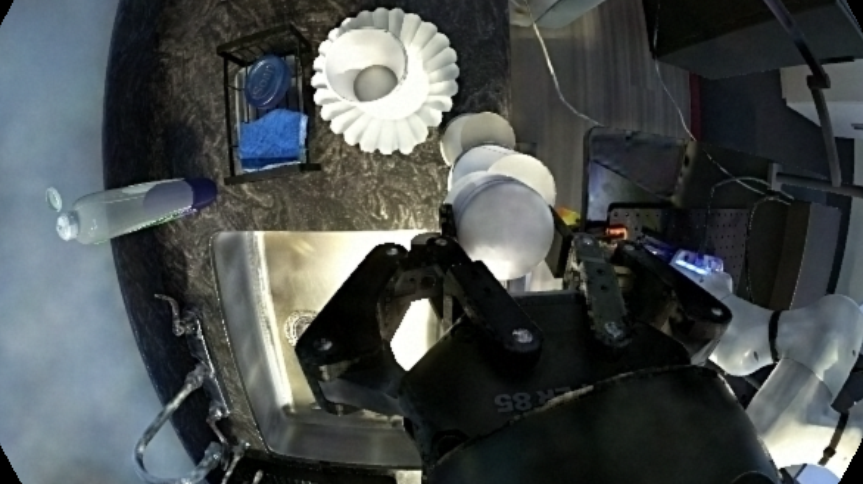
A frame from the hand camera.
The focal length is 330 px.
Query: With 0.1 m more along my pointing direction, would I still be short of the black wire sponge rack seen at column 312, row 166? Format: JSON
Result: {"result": true}
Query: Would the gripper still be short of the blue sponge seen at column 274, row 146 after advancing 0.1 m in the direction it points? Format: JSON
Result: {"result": true}
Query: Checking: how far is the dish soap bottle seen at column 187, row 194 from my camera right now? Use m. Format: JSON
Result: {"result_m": 0.355}
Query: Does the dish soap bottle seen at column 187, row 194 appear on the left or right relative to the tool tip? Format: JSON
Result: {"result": "left"}
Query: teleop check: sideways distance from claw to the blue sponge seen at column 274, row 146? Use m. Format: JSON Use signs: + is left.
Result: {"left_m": 0.219}
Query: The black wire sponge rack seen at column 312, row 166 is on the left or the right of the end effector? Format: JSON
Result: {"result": "left"}
